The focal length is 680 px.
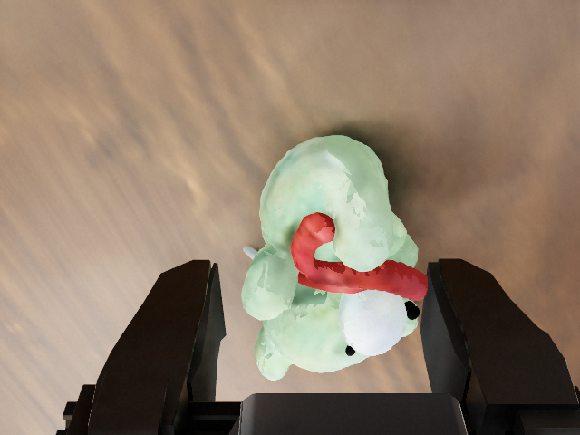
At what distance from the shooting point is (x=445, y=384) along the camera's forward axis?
0.13m

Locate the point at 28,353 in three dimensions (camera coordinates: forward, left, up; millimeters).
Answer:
(203, 78, -41)

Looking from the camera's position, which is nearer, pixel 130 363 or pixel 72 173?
pixel 130 363

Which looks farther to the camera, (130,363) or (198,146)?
(198,146)

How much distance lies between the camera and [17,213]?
0.17 m

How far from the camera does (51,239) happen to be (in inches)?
7.04

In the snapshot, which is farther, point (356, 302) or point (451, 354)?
point (356, 302)

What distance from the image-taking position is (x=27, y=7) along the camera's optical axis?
5.66 inches

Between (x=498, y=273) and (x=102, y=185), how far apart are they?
0.11m

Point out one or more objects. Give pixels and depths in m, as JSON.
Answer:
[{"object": "green plush toy", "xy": [350, 247], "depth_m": 0.133}]

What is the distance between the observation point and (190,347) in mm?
128

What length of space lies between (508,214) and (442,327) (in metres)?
0.05

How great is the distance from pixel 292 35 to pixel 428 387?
12.0cm

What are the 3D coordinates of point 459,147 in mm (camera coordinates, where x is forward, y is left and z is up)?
(162, -41, 17)

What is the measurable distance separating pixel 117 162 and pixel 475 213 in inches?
3.58

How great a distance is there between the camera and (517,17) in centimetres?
14.5

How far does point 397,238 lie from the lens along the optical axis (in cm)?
14.7

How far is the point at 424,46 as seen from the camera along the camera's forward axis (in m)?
0.15
